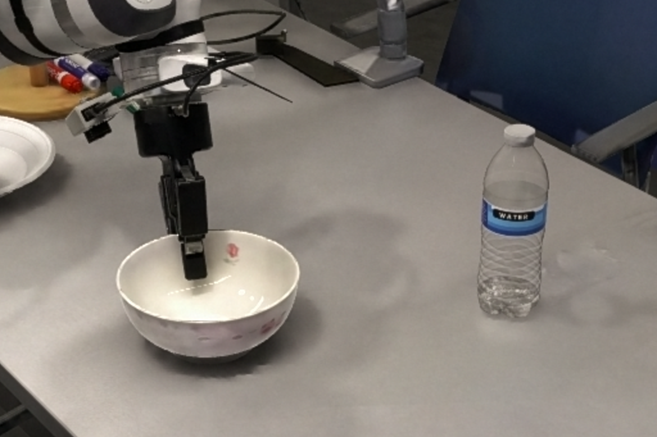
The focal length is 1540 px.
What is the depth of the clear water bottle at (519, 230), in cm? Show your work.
True size ≈ 6.1 cm
Edges: (481, 228), (543, 232)
Size in pixels = sqrt((543 - 481)^2 + (232 - 228)^2) = 62 px
Depth = focal length * true size / size in pixels = 1540 * 6.1 / 62 = 151.5 cm
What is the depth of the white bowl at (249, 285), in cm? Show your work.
True size ≈ 17.5 cm
Edges: (120, 296), (294, 296)
Size in pixels = 294 - 120 = 174 px
Depth = focal length * true size / size in pixels = 1540 * 17.5 / 174 = 154.9 cm
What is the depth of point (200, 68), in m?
1.427
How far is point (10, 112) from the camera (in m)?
1.946
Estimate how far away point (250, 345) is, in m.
1.450
